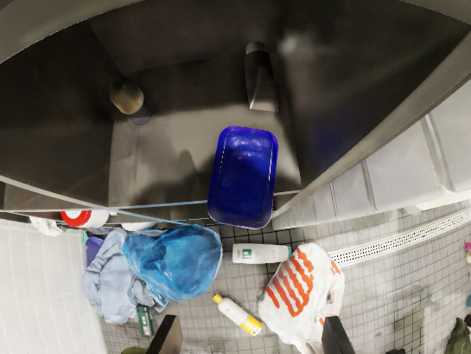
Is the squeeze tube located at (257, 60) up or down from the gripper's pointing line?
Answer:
up
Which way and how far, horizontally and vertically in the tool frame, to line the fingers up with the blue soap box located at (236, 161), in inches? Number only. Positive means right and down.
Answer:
[-0.7, -3.4]
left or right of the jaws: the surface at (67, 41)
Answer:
left
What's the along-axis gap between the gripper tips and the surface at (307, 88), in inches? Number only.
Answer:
3.8
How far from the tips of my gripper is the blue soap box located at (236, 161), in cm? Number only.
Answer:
15.3
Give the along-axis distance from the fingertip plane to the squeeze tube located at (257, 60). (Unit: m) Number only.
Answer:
0.177
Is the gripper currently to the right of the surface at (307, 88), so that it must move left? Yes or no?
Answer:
no
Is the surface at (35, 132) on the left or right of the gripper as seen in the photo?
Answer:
left
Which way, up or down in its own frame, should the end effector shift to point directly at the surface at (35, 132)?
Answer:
up
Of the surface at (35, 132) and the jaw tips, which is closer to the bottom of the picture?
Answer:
the jaw tips
